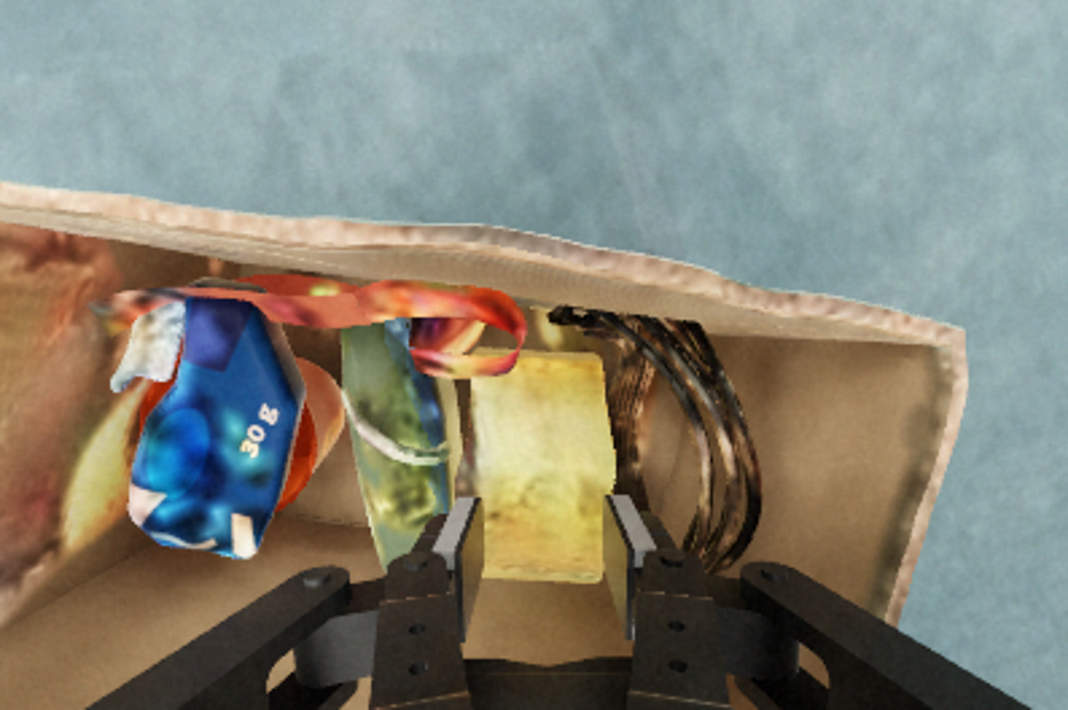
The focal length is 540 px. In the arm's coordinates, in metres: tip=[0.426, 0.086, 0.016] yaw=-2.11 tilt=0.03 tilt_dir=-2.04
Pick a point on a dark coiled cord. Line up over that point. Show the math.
Dark coiled cord: at (620, 396)
Going straight down, the gripper lands at: (539, 501)
Gap right in the picture ≈ 0.041 m
Gap up in the picture ≈ 0.019 m
Picture right, in the arm's axes = (cos(yaw), sin(yaw)) = (cos(-2.11), sin(-2.11)) = (-0.513, -0.858)
Picture up, in the arm's axes = (-sin(yaw), cos(yaw)) = (0.858, -0.513)
Move = gap right * picture right + gap up * picture up = 0.041 * (-0.513, -0.858) + 0.019 * (0.858, -0.513) = (-0.005, -0.045) m
Goal = tip + move = (0.426, 0.086) + (-0.005, -0.045) = (0.421, 0.041) m
Length of the move = sqrt((-0.005)^2 + (-0.045)^2) = 0.045 m
Lined up already (within 0.02 m)? 0.045 >= 0.02, so no
